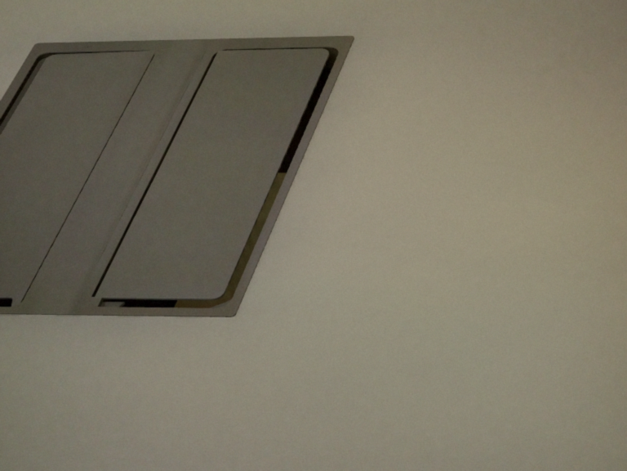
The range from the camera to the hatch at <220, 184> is 2.1 metres.
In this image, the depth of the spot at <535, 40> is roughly 2.2 metres.
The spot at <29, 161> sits 2.2 metres from the camera.
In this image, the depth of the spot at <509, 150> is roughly 2.0 metres.
